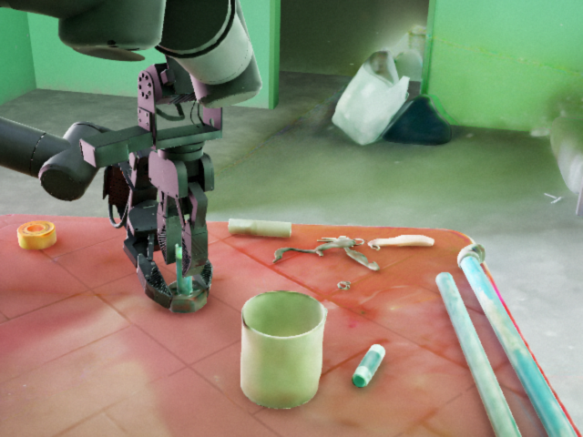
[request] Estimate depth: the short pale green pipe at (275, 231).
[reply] 1181 millimeters
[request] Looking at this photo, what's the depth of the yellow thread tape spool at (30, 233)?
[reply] 1127 millimeters
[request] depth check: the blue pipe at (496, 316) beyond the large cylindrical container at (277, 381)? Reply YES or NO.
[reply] YES
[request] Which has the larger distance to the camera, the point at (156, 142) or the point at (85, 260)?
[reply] The point at (85, 260)
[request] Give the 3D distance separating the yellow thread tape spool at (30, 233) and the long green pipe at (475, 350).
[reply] 709 millimeters
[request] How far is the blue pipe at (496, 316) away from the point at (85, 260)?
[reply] 622 millimeters
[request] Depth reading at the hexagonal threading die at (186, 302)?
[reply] 967 millimeters
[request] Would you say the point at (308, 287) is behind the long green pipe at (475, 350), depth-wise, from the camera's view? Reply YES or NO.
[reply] YES
